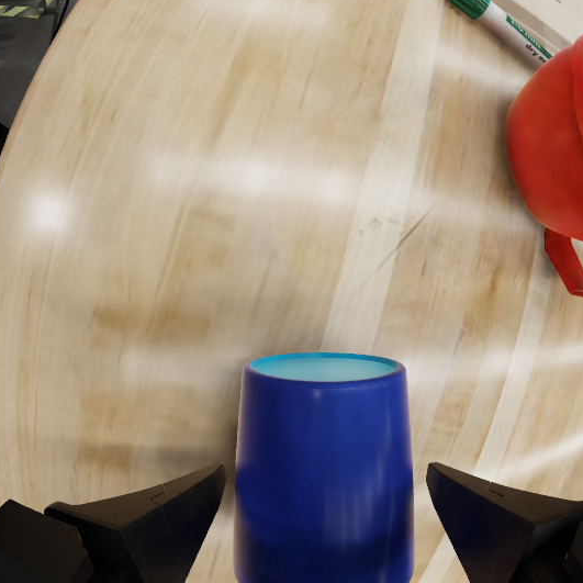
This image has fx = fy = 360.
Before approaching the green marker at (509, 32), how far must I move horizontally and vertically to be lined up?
13.0 centimetres to the right and 24.5 centimetres up, roughly.

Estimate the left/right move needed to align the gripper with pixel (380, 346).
Probably 2.8 centimetres to the right.

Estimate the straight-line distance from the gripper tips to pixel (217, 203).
About 12.5 centimetres.

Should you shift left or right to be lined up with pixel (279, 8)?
Left, that's it.

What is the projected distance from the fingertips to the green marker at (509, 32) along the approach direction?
7.9 centimetres ahead.

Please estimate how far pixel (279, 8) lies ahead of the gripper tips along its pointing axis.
Still 4.2 centimetres.

